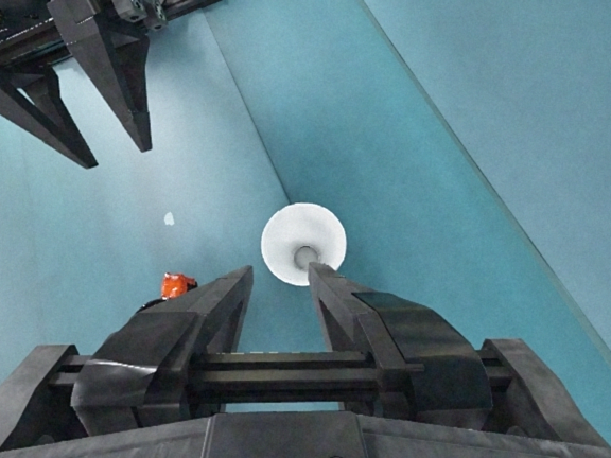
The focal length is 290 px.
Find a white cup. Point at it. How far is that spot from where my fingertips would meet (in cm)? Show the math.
Where the fingertips would meet: at (280, 269), depth ≈ 16.6 cm
White cup: at (303, 216), depth ≈ 30.8 cm
Ahead = object depth - fingertip depth = 30.8 - 16.6 = 14.2 cm
Right of the fingertips ≈ 2.4 cm
Down from the fingertips ≈ -3.6 cm
Straight-line distance = √(ahead² + right² + down²) = √(14.2² + 2.4² + (-3.6)²) = 14.8 cm
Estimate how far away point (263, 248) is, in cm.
27.8
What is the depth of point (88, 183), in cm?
41.6
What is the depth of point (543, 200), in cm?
29.9
